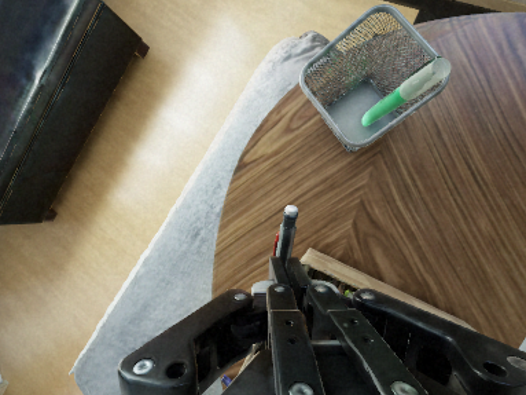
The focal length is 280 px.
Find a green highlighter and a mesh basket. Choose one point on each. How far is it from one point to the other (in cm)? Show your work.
Green highlighter: at (390, 103), depth ~ 27.9 cm
Mesh basket: at (337, 113), depth ~ 35.8 cm
Difference in the image plane ~ 3.5 cm
Depth difference = 35.8 - 27.9 = 7.9 cm
Total distance = sqrt(difference in the image plane**2 + depth difference**2) = sqrt(3.5**2 + 7.9**2) = 8.6 cm
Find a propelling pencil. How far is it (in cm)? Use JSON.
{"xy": [287, 227], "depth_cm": 14.8}
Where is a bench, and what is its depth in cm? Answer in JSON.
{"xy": [63, 69], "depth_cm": 121.0}
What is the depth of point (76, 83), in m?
1.296
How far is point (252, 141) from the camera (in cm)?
39.4
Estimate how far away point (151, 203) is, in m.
1.542
